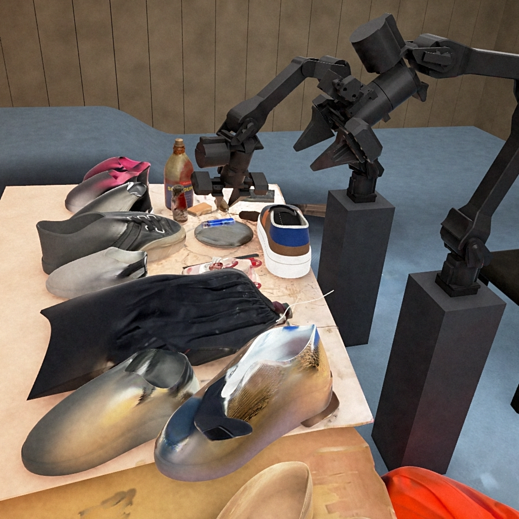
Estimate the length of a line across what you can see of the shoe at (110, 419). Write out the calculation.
Real size ≈ 10.4 cm
Edge pixels: (87, 382), (129, 450)
Size in the image = √((129 - 87)² + (450 - 382)²) = 80 px
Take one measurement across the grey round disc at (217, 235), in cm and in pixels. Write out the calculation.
Real size ≈ 13.5 cm
Edge pixels: (195, 237), (253, 232)
Size in the image = √((253 - 195)² + (237 - 232)²) = 58 px
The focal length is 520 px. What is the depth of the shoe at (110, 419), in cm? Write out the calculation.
Depth = focal length × real size / size in the image = 520 × 10.4 / 80 = 67.6 cm
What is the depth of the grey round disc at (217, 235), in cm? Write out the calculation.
Depth = focal length × real size / size in the image = 520 × 13.5 / 58 = 121.0 cm
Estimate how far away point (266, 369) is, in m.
0.672
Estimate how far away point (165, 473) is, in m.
0.623
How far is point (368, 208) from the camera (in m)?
1.389
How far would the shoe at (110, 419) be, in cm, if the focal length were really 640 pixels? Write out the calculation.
Depth = focal length × real size / size in the image = 640 × 10.4 / 80 = 83.2 cm
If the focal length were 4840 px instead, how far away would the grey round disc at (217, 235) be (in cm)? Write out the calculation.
Depth = focal length × real size / size in the image = 4840 × 13.5 / 58 = 1126.6 cm
